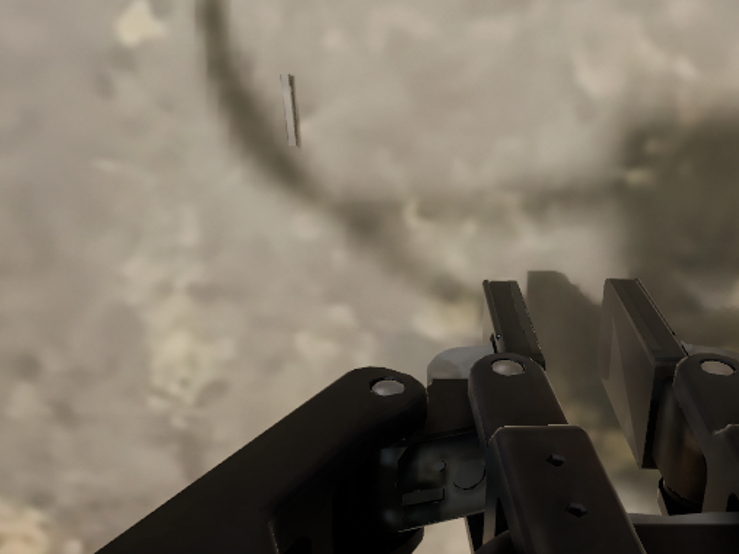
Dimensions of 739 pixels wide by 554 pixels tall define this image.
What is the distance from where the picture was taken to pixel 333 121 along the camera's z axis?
18.7 cm

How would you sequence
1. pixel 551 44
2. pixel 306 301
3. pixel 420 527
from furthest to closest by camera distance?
pixel 306 301 > pixel 551 44 > pixel 420 527

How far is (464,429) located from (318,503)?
27 mm

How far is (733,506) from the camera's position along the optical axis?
9.9 cm

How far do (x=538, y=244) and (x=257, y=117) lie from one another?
2.86 inches

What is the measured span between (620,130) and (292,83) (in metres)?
0.076

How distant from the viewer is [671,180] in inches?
7.41

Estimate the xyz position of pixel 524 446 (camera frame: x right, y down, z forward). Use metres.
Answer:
(0.018, 0.020, 0.097)

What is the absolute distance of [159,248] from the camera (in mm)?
201

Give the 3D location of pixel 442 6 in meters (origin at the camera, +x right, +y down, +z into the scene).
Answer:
(0.016, -0.059, 0.177)

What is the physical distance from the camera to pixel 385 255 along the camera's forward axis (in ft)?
0.651

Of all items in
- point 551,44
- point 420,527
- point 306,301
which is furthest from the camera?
point 306,301

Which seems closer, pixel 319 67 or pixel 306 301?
pixel 319 67

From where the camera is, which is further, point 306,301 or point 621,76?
point 306,301

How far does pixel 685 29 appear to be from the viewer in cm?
17.6

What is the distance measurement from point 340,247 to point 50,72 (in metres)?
0.076

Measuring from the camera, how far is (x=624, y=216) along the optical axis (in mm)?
192

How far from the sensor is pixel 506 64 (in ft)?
0.592

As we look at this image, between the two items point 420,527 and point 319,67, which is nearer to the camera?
point 420,527

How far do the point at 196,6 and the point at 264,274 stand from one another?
64 mm

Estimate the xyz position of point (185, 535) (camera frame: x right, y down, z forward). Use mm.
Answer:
(-19, 27, 89)

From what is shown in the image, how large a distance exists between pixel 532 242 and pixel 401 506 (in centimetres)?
9.3

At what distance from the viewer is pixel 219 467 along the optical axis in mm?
101
